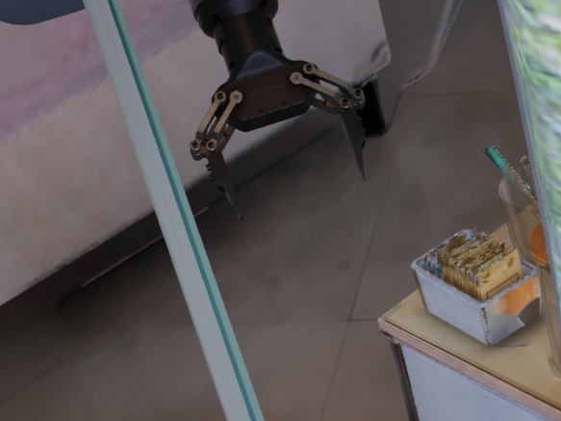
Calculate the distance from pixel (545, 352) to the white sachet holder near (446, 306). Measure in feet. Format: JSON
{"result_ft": 0.3}
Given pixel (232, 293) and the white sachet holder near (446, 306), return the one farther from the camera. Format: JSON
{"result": "pixel (232, 293)"}
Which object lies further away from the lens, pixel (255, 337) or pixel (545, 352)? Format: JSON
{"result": "pixel (255, 337)"}
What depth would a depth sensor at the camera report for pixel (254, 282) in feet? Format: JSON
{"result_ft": 10.7}
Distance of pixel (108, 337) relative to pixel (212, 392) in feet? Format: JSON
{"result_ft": 0.9}
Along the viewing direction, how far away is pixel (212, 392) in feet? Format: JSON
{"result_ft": 10.0}
